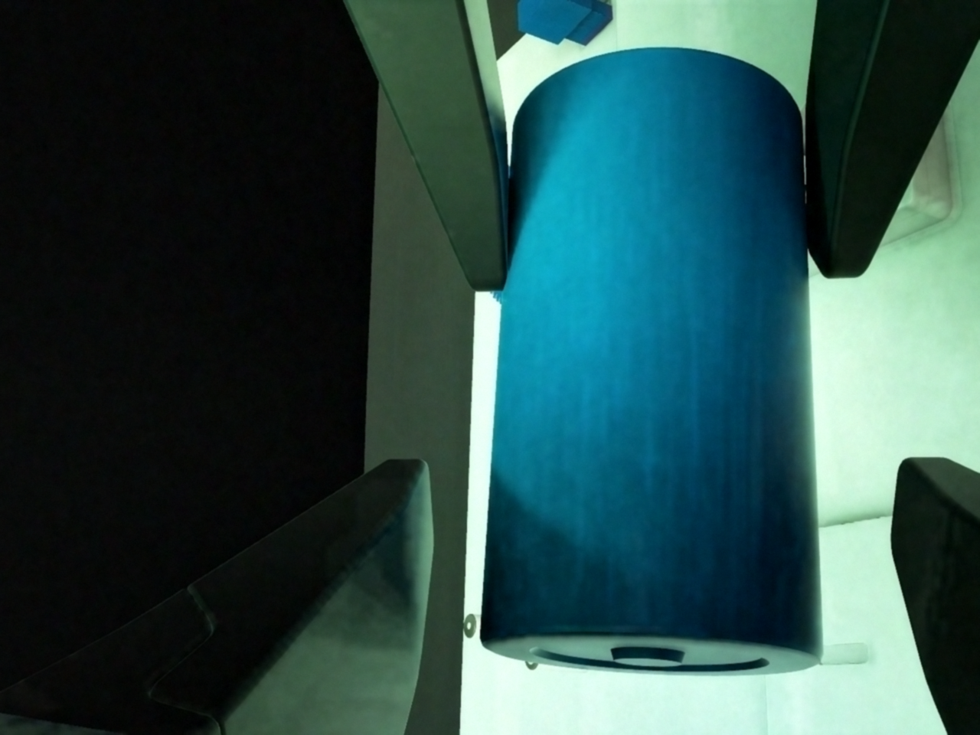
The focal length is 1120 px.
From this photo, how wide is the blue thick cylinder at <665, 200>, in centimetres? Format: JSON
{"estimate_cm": 3.1}
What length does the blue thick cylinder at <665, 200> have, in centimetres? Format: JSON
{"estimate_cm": 6.1}
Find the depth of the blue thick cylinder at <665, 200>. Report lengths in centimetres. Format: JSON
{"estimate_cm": 10.6}
